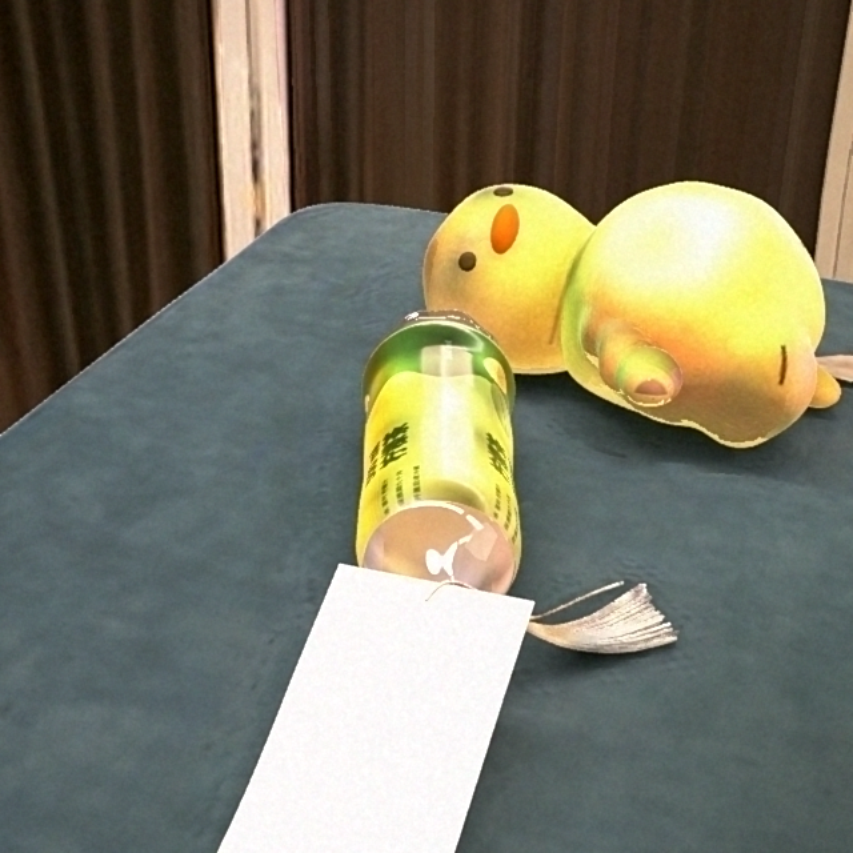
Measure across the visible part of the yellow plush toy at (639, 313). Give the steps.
Physical size ≈ 11.0 cm
Edges: (610, 400), (685, 182)
Size in the image = √((685 - 610)² + (400 - 182)²) = 231 px
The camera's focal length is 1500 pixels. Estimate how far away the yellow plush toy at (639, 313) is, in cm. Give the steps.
Distance = focal length · physical size / size in the image = 1500 · 11.0 / 231 = 71.4 cm
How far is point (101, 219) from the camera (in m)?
1.236
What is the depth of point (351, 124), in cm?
128.9
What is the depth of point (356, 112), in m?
1.285
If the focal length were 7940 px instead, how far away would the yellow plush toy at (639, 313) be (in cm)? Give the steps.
Distance = focal length · physical size / size in the image = 7940 · 11.0 / 231 = 378.1 cm
